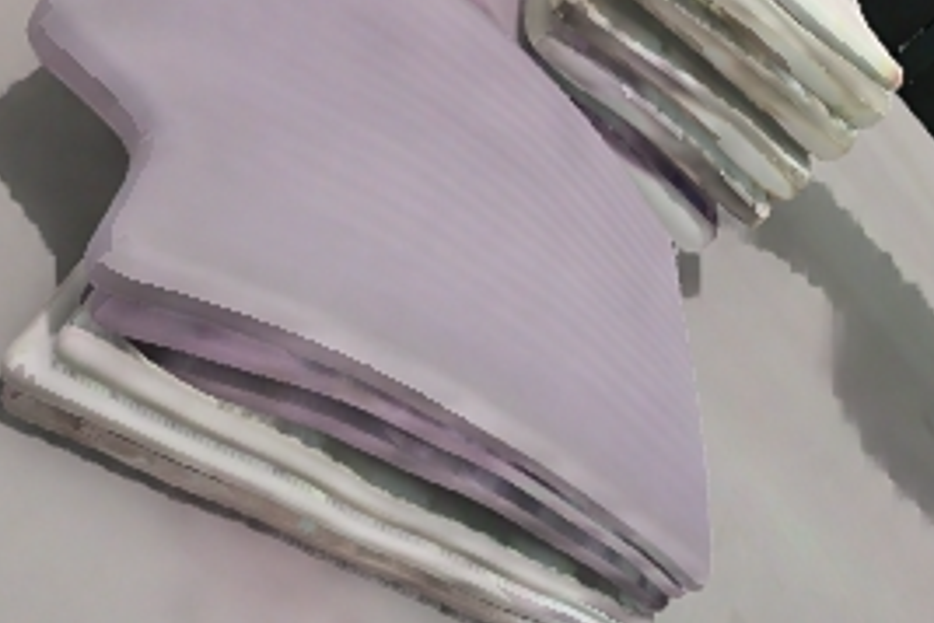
Hey, how wide's the folded lilac cloth near x=407, y=313 (mm)? Answer in a sentence.
Answer:
The folded lilac cloth near x=407, y=313 has a width of 166 millimetres.
Need depth of the folded lilac cloth near x=407, y=313 from the camera. I need it in mm. Answer in a sentence.
Answer:
The camera is separated from the folded lilac cloth near x=407, y=313 by 226 millimetres.
